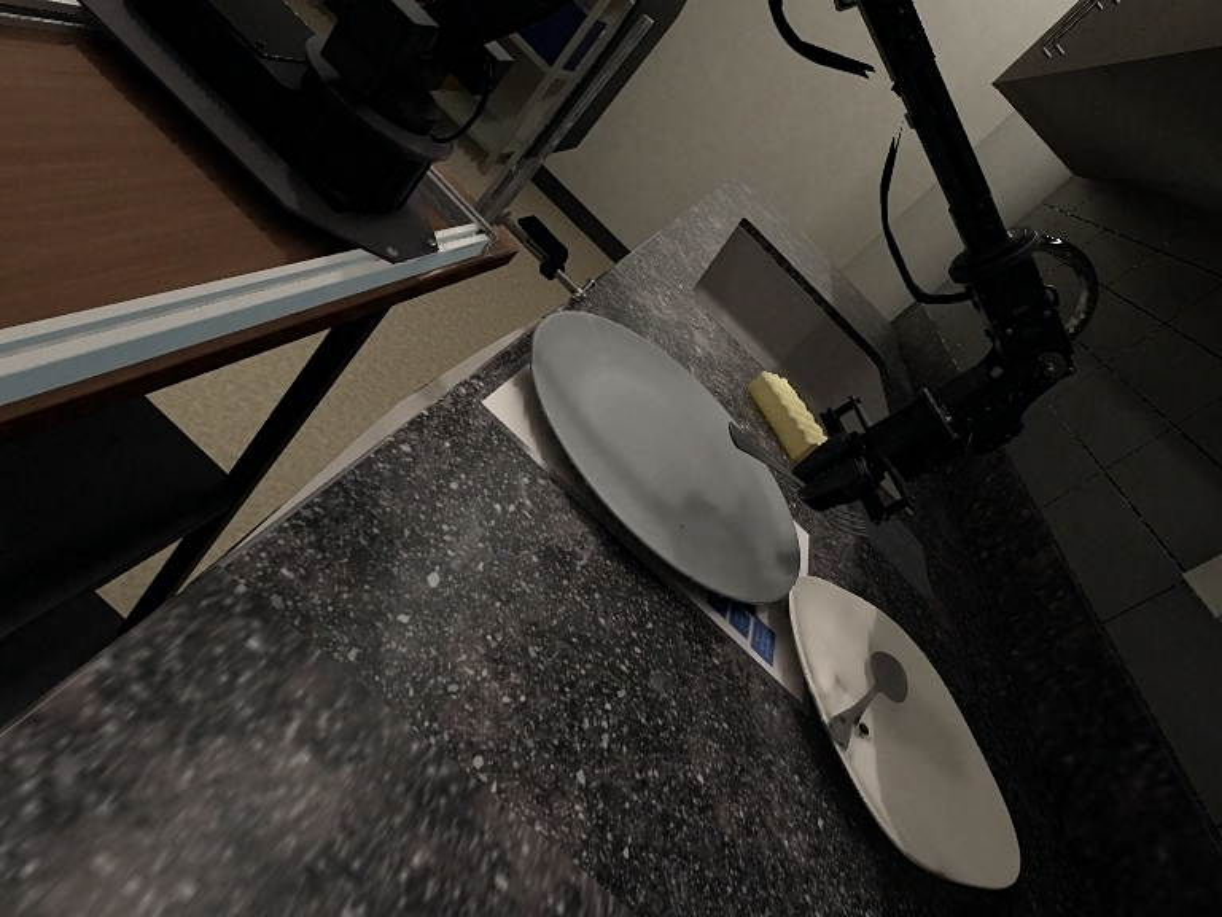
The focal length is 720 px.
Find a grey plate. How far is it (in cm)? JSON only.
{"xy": [686, 451], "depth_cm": 57.2}
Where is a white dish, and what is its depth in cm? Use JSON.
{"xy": [906, 790], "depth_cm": 47.3}
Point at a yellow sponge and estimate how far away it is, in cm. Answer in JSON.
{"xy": [778, 414], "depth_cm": 76.4}
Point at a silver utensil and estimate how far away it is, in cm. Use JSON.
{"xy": [887, 674], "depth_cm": 55.9}
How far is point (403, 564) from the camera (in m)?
0.315
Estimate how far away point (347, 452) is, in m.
0.410
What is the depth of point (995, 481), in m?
1.090
